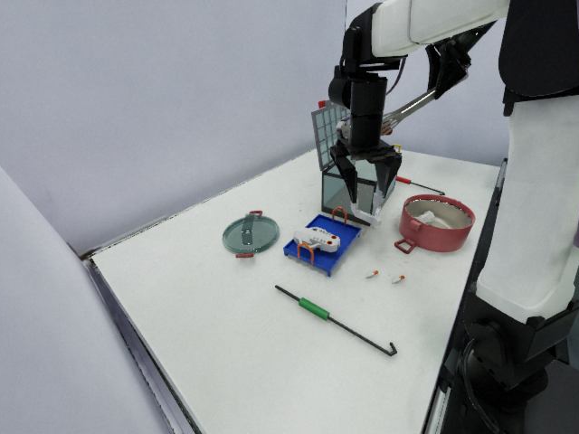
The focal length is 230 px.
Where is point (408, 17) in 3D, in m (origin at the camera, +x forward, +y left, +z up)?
(0.252, -0.138, 0.226)

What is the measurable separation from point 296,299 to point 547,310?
321 millimetres

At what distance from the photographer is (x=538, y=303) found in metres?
0.195

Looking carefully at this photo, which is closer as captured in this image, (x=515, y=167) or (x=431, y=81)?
(x=515, y=167)

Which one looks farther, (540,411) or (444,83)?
(444,83)

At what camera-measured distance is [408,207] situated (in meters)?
0.565

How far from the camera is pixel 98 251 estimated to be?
2.052 ft

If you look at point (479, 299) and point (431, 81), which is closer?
point (479, 299)

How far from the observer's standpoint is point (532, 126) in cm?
16.7

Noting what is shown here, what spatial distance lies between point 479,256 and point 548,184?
0.390m

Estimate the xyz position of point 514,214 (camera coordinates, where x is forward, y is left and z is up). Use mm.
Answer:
(198, -208, 2)

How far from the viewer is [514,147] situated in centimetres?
18.5

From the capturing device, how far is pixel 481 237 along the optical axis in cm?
52.4

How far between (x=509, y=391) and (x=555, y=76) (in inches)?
12.21

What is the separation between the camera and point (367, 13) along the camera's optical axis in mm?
297

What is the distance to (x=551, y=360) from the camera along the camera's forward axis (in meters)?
0.238

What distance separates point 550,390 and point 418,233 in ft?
0.950
